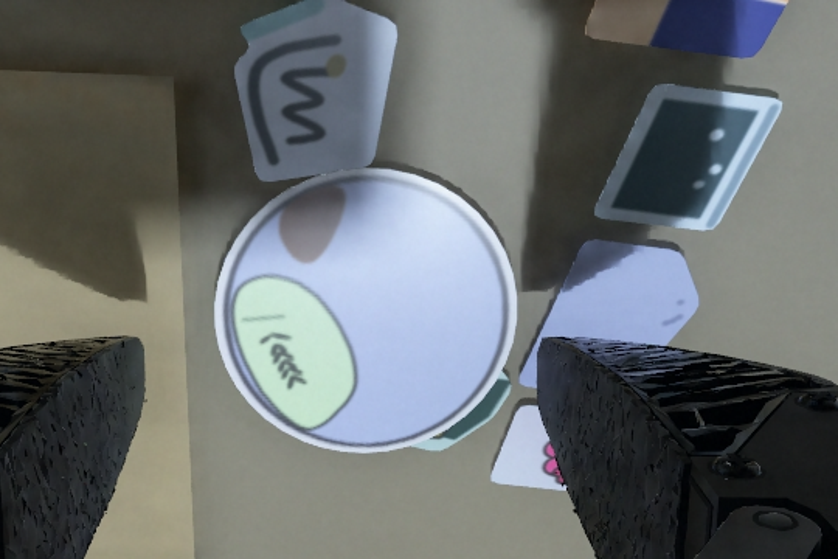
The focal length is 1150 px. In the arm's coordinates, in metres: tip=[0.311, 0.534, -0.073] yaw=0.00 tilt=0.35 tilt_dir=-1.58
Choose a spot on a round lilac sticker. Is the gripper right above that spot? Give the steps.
Round lilac sticker: at (371, 364)
Where the gripper would land: (341, 324)
Gap right in the image ≈ 0.006 m
Gap up in the image ≈ -0.008 m
Image right, in the arm's axes = (cos(yaw), sin(yaw)) = (cos(0.00), sin(0.00)) = (1.000, 0.000)
Image up, in the arm's axes = (-sin(yaw), cos(yaw)) = (0.000, 1.000)
Move = gap right · image right + gap up · image up = 0.006 · (1.000, 0.000) + (-0.008) · (0.000, 1.000) = (0.006, -0.008) m
Goal = tip + move = (0.311, 0.534) + (0.006, -0.008) = (0.317, 0.526) m
Length of the move = √(0.006² + (-0.008)²) = 0.010 m
Lined up (within 0.02 m)? 0.010 < 0.02, so yes
